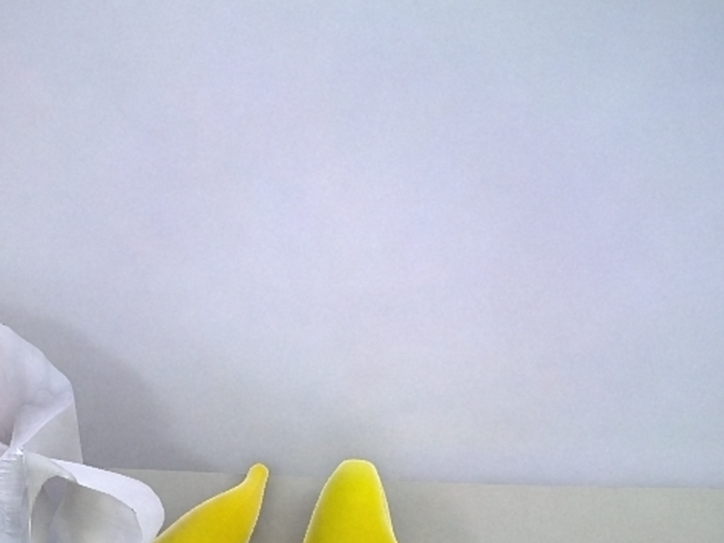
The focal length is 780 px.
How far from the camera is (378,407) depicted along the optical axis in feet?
1.295

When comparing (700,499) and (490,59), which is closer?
(490,59)

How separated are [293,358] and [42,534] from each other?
158mm

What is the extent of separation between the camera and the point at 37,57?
1.165 ft

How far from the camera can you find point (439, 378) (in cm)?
38.7

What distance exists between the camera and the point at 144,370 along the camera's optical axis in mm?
399

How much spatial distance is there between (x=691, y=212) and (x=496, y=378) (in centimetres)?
11.8

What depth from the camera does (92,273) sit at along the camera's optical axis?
0.385 metres

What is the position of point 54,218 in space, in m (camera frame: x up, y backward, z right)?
(0.026, -0.378, -0.150)

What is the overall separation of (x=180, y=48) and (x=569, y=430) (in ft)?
0.856

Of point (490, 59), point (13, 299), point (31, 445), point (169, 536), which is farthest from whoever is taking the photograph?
point (13, 299)

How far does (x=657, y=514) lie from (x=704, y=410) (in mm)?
60

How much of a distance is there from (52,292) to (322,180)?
5.90 inches

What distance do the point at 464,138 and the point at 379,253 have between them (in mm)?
66

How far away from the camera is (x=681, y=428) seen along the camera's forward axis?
0.385 metres

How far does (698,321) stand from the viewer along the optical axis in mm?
367

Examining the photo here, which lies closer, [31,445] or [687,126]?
[31,445]

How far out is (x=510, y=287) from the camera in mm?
370

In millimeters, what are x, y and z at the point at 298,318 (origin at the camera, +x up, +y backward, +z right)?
(-23, -383, -31)

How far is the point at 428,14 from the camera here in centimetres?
33.6

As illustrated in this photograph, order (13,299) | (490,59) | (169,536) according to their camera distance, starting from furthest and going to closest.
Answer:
(13,299) > (490,59) > (169,536)

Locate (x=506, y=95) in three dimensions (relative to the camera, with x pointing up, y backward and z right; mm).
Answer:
(77, -344, 63)

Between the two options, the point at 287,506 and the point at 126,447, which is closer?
the point at 287,506
